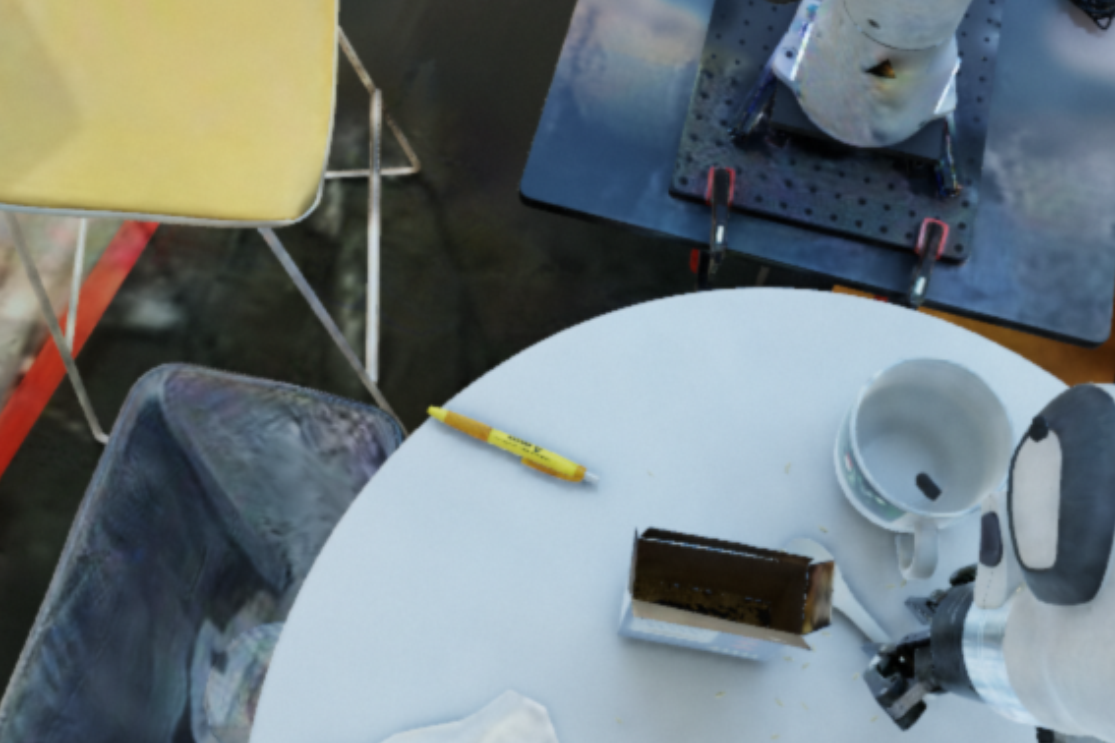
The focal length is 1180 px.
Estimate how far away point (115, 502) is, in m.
1.173
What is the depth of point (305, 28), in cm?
134.9
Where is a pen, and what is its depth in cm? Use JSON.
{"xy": [571, 472], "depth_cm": 87.3}
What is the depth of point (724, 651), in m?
0.836
